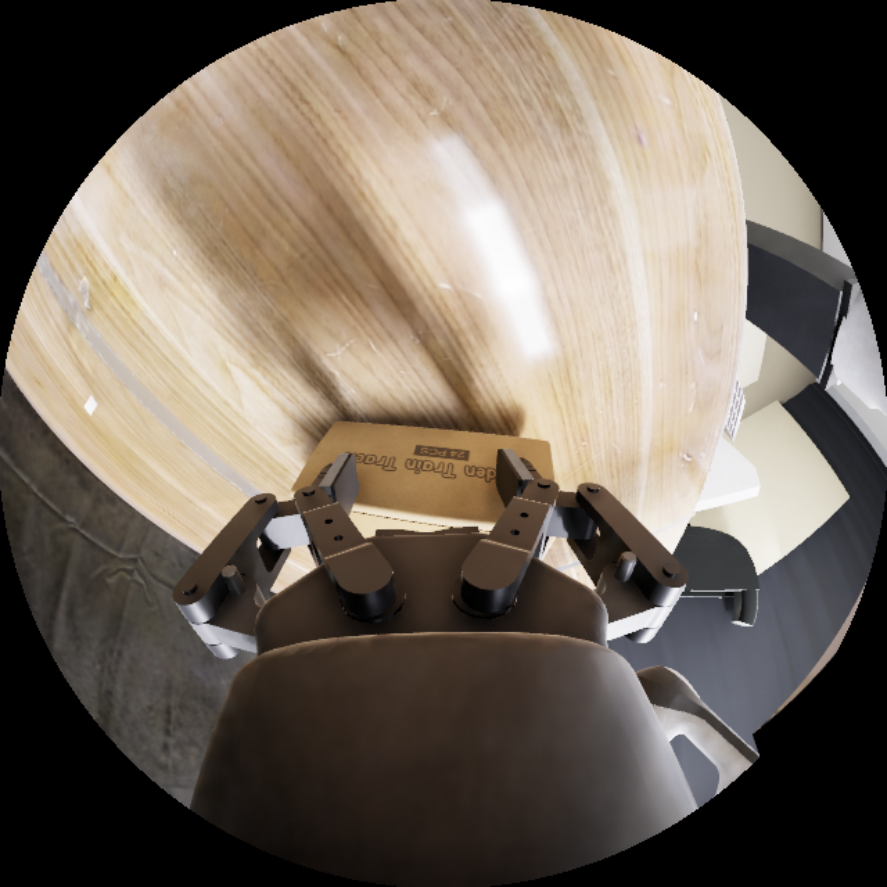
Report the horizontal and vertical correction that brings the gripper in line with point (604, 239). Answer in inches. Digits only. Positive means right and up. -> [+3.8, +5.0]
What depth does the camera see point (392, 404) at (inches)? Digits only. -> 7.8
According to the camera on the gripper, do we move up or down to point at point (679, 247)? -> up
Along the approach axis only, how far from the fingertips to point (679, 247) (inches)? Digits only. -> 0.2
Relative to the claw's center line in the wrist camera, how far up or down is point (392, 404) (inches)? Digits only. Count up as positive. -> +0.8
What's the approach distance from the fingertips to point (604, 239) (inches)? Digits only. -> 0.4
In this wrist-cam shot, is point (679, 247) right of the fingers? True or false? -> true
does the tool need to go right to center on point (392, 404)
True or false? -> false
